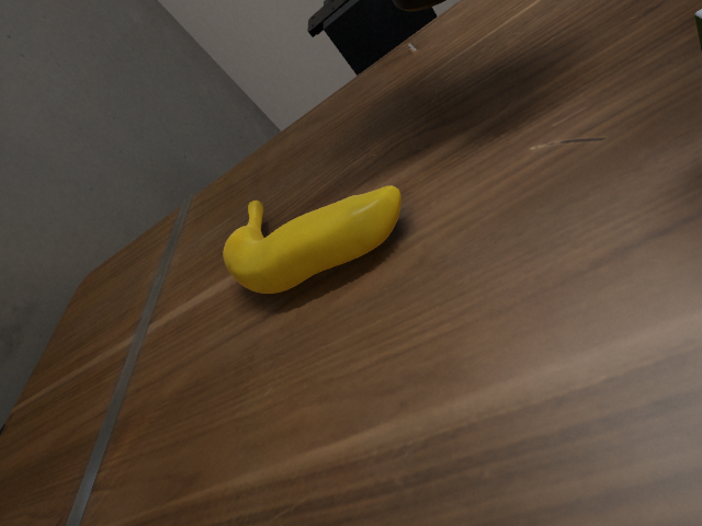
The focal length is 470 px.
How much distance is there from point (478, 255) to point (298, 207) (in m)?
0.190

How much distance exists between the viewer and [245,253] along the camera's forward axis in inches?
12.36

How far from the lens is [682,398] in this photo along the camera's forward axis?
14.7 centimetres

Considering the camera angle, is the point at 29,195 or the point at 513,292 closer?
the point at 513,292

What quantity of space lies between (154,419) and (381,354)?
191 mm

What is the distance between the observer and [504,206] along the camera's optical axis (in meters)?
0.244

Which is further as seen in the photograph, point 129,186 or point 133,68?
point 133,68

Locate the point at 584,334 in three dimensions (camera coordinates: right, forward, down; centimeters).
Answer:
(8.8, 17.8, 2.7)

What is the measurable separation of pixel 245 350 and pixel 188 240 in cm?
22.8

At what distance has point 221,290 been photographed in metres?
0.383

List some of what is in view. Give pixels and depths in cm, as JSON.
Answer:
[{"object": "toy banana", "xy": [249, 265], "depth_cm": 30.3}]

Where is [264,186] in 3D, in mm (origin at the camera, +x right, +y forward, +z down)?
(-84, 456, -74)

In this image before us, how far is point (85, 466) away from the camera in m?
0.350

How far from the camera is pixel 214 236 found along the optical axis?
0.461 metres

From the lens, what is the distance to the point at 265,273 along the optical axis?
29.3cm

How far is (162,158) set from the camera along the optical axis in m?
0.936

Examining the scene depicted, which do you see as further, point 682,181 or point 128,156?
point 128,156

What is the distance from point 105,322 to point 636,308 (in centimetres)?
49.8
